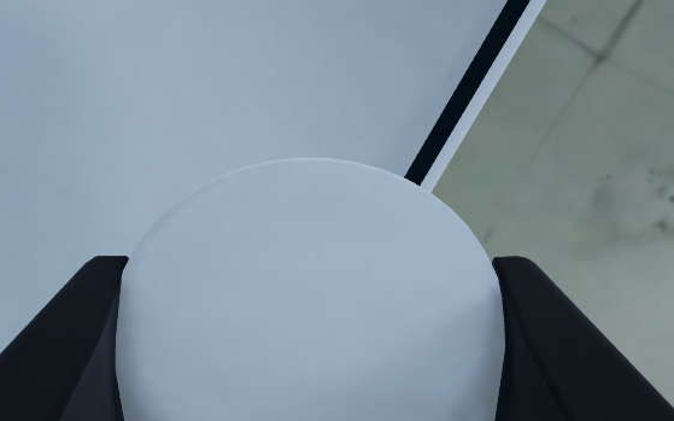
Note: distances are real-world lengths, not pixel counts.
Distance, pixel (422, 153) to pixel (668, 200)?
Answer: 79.7 centimetres.
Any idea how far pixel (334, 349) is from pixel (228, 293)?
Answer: 0.9 centimetres.
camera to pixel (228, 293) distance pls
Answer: 10.6 centimetres.
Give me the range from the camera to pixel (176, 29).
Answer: 31.3 centimetres.
